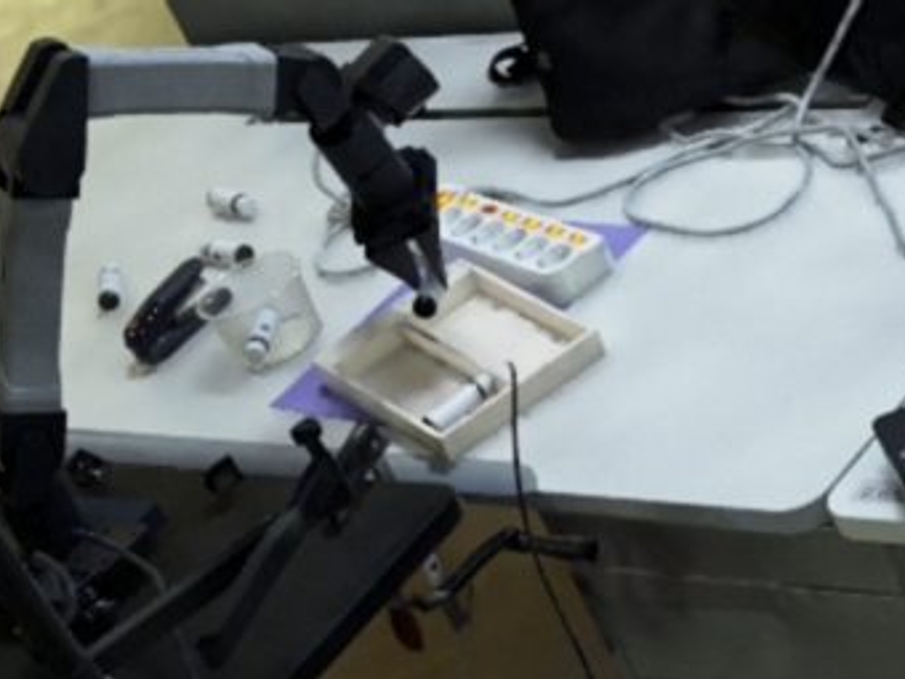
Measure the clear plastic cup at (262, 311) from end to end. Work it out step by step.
Actual size ≈ 9.9 cm
Opposite edges: (218, 334), (306, 290)
Apparent size = √((306 - 218)² + (334 - 290)²) = 98 px
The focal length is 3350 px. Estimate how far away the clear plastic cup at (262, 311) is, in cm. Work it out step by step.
Distance from the camera = focal length × actual size / apparent size = 3350 × 9.9 / 98 = 338.4 cm
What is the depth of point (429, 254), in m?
3.121
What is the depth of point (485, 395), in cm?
310.4
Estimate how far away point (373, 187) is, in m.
3.075
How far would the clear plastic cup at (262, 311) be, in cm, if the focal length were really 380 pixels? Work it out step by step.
Distance from the camera = focal length × actual size / apparent size = 380 × 9.9 / 98 = 38.4 cm
